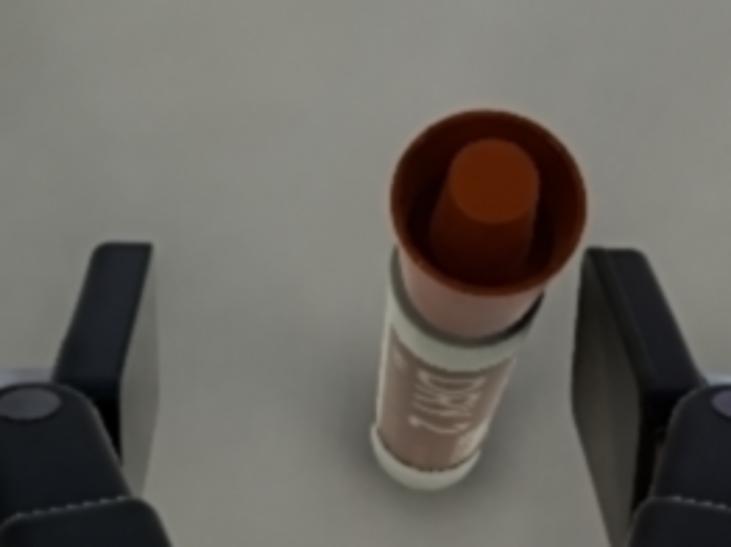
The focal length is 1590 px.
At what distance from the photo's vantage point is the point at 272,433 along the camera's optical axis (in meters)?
0.262

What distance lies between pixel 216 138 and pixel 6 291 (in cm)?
4.5

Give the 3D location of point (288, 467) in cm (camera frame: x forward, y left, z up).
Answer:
(26.0, 1.3, -3.2)

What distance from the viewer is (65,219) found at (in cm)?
27.3

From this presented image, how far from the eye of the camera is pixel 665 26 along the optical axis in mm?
284

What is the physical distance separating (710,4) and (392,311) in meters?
0.132

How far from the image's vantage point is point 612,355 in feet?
0.531

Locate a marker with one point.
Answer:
(428, 394)

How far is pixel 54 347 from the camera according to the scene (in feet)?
0.872

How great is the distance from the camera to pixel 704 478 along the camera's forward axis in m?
0.128

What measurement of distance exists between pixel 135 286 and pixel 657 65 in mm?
144

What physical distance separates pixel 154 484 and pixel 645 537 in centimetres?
15.6

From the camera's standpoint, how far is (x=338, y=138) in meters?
0.277

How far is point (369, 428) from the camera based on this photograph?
0.262 meters

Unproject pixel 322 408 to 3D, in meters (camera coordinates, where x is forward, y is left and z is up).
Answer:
(0.263, 0.007, -0.022)
